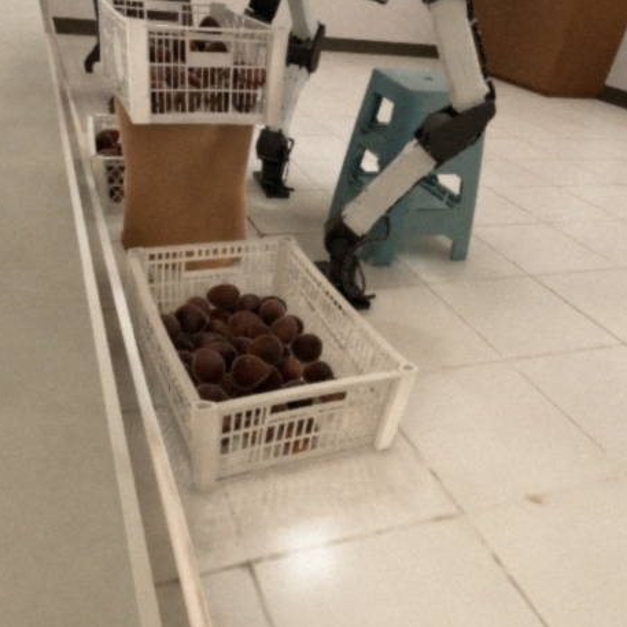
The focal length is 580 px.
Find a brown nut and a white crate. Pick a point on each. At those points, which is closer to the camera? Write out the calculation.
Brown nut: at (308, 345), depth ≈ 96.5 cm
White crate: at (338, 439), depth ≈ 81.5 cm
Depths: 81.5 < 96.5
Answer: white crate
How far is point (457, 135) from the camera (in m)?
1.011
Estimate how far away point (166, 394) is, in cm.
89.5
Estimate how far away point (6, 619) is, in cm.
59.3
